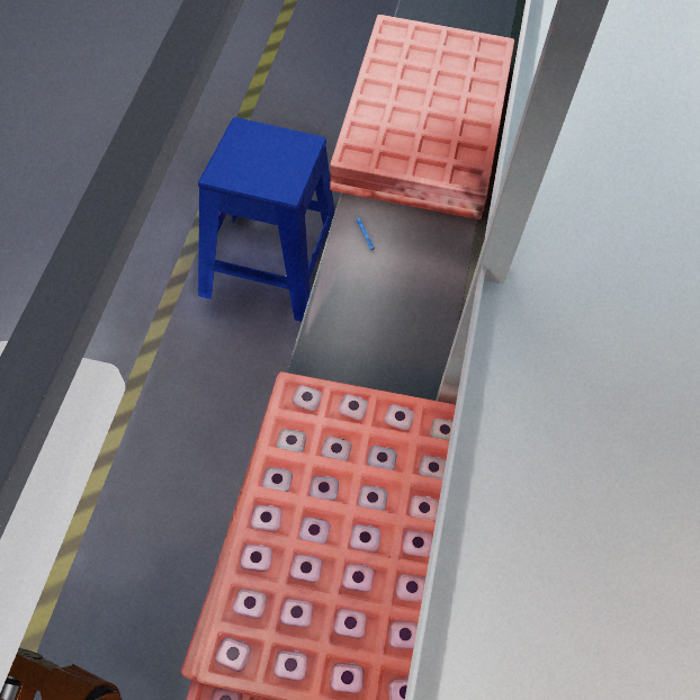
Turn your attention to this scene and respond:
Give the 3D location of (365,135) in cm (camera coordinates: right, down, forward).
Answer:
(3.3, -46.9, 169.4)

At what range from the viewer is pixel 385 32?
1.86m

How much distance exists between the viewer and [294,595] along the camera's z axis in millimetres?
1144

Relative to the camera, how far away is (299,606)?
1138mm

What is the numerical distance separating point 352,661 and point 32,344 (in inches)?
32.03

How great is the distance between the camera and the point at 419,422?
4.233 ft

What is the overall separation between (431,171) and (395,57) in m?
0.34

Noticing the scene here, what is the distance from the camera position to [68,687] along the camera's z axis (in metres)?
0.98

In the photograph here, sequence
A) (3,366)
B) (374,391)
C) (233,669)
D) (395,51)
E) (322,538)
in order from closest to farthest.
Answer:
(3,366)
(233,669)
(322,538)
(374,391)
(395,51)

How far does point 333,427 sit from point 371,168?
625mm

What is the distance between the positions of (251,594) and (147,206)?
76.6cm

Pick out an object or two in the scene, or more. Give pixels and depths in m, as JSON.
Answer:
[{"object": "rounded square block", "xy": [359, 404], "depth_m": 1.303}]

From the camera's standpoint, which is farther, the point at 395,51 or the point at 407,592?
the point at 395,51

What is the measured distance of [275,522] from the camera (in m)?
1.20

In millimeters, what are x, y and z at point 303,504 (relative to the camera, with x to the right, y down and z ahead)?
(-73, 243, 1213)

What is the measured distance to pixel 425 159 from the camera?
1652 mm

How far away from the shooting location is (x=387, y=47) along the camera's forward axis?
6.023 ft

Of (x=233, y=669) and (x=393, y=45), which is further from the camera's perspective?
(x=393, y=45)
